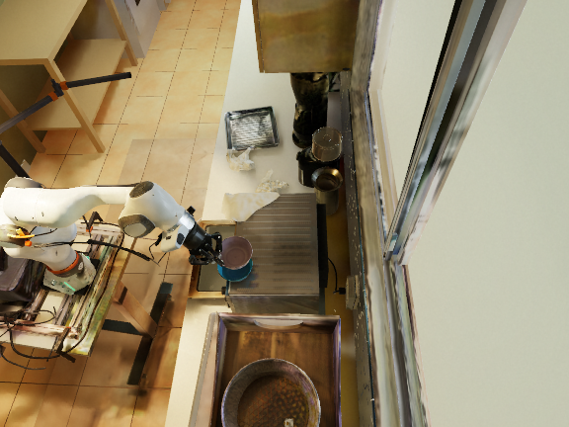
Q1. Find which of the spot at 273,132 and the coffee grinder near 326,139 lies farther from the camera.
(A) the spot at 273,132 (B) the coffee grinder near 326,139
A1. A

Q2. Which one is closer up, the spot at 48,368 or the dark appliance near 314,116?
(A) the spot at 48,368 (B) the dark appliance near 314,116
A2. B

Q3. Checking: how far is the coffee grinder near 326,139 from the crumpled white paper near 234,161?
(A) 0.1 m (B) 0.2 m (C) 1.0 m (D) 0.5 m
A3. D

Q4. How far is the baking tray near 273,125 from where the picture was taken?
(A) 2.1 m (B) 4.3 m (C) 8.8 m
A4. A

Q5. How far off is the rectangular ridged tray near 243,134 from whoever took this picture?
(A) 2.1 m (B) 0.8 m (C) 1.3 m (D) 0.5 m
A5. A

Q6. depth from camera for the crumpled white paper near 234,161
(A) 4.6 m (B) 3.0 m (C) 2.0 m (D) 1.3 m
A6. C

Q7. Can you tell me which is farther away, the spot at 363,156 or the spot at 367,241?
(A) the spot at 367,241 (B) the spot at 363,156
A7. B

